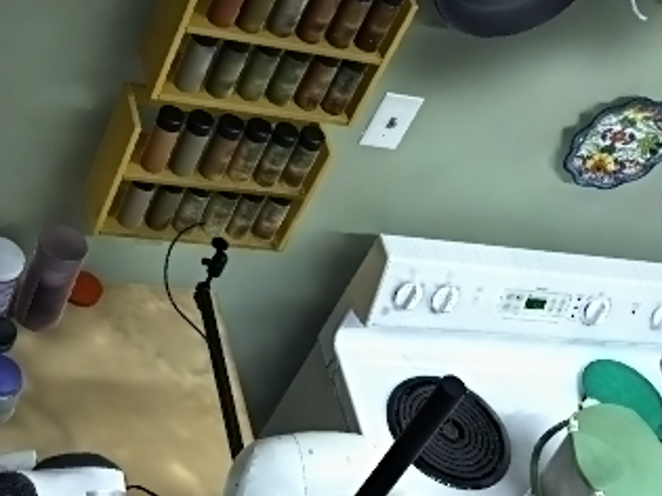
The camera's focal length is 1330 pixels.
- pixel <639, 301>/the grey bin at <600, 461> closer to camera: grey bin at <600, 461>
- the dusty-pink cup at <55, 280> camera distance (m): 2.08
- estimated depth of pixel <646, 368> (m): 2.73
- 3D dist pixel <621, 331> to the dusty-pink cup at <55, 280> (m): 1.10
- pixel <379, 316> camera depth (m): 2.31
